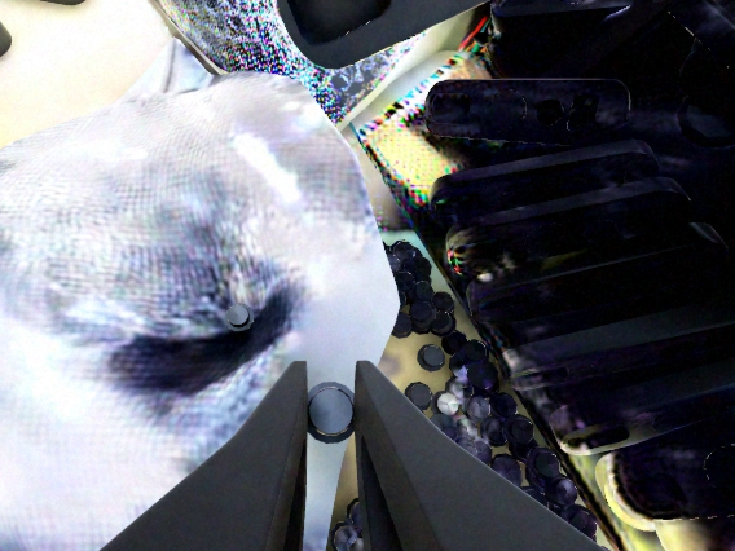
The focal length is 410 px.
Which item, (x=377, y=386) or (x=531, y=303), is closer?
(x=377, y=386)

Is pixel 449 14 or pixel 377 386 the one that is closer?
pixel 377 386

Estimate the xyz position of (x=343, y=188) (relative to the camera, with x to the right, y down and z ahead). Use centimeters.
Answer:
(-1.0, -3.5, 16.4)

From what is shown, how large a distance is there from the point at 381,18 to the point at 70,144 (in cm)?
17.2

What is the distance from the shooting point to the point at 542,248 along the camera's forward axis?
190 mm

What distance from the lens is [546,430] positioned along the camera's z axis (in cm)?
18.6

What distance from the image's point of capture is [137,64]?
0.244 metres

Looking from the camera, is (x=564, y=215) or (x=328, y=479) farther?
(x=564, y=215)

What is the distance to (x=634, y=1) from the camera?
0.645 feet

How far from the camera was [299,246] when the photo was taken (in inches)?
6.22

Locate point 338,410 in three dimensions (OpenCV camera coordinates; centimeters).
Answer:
(-0.6, 2.9, 8.5)

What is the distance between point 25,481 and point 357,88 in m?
0.218

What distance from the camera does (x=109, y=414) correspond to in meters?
0.126

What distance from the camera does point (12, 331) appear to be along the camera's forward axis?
0.126m

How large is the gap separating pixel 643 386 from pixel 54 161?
0.845ft

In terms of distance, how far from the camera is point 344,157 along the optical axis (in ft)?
0.557

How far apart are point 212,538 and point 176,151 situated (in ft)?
0.582
